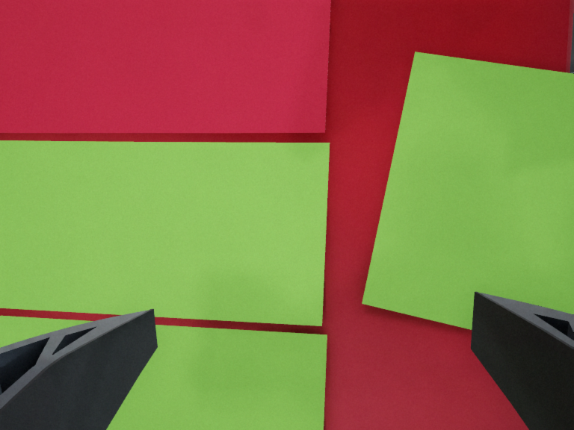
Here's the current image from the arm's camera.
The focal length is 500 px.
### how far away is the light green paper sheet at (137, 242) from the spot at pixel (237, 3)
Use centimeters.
11.7 centimeters

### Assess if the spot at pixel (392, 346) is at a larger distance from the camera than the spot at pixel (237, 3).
no

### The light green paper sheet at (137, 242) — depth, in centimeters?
20.5 centimeters

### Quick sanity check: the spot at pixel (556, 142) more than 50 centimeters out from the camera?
no

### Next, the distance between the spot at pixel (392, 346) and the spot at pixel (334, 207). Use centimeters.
5.8 centimeters

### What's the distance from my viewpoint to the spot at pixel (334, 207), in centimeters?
19.9 centimeters

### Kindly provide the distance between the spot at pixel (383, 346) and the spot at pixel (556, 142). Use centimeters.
10.3 centimeters

